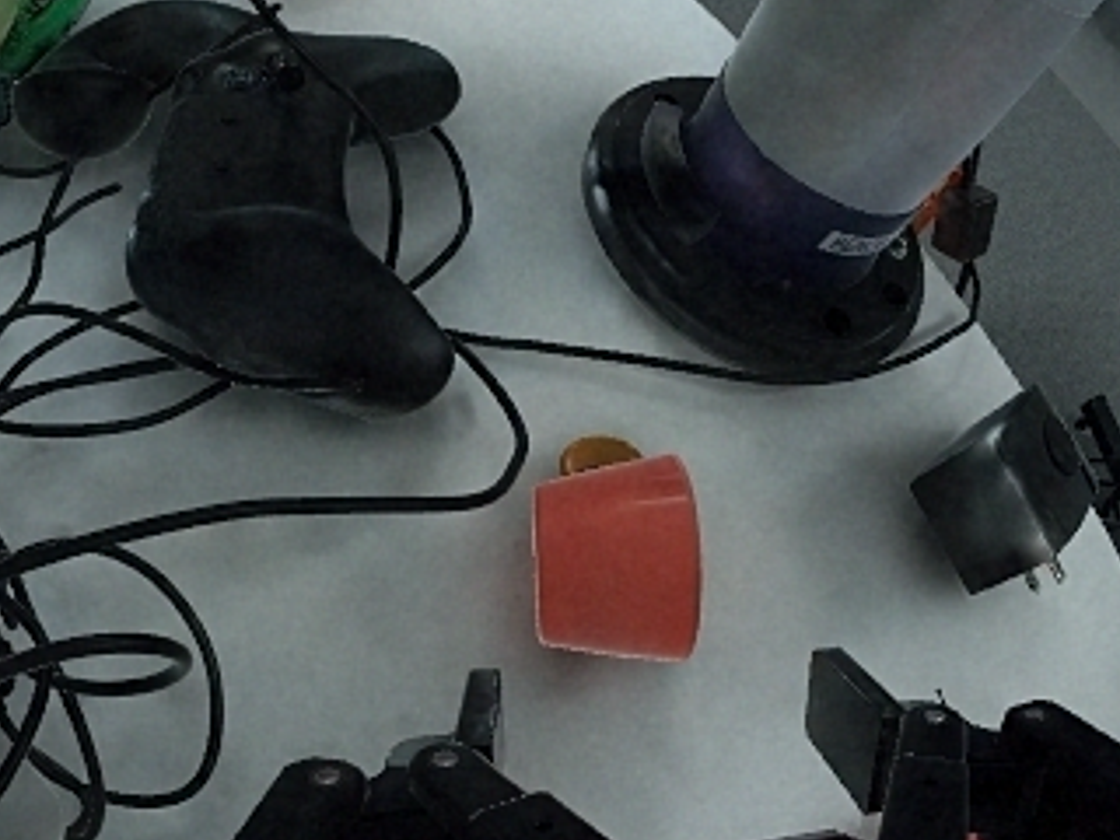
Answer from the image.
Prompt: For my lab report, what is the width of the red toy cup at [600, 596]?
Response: The red toy cup at [600, 596]: about 4.1 centimetres.

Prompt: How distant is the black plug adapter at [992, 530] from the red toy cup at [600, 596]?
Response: About 15.3 centimetres, straight-line.

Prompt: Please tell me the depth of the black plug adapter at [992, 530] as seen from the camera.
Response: The depth is 22.8 centimetres.

